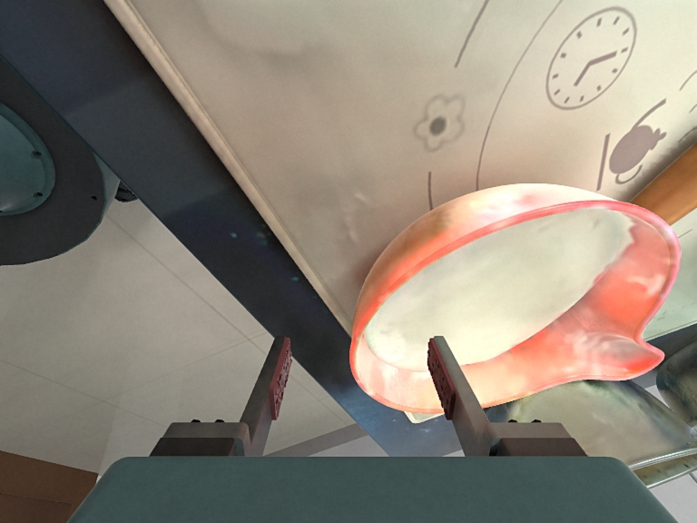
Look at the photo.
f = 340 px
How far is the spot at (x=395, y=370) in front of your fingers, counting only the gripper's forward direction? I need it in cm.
roughly 3.6 cm

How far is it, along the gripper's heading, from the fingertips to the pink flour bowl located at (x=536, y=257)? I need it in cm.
roughly 1.2 cm

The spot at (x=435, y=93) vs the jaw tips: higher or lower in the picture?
higher

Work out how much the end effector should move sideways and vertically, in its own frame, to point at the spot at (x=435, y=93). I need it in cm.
right: 3.2 cm, then up: 12.5 cm

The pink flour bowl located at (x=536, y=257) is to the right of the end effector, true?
yes

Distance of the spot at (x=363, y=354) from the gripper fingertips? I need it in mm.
roughly 20 mm

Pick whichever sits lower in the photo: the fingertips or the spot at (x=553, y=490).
the spot at (x=553, y=490)

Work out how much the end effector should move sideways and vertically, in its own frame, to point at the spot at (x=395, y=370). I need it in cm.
right: 2.6 cm, then down: 4.1 cm

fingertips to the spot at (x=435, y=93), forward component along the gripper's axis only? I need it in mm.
roughly 8 mm

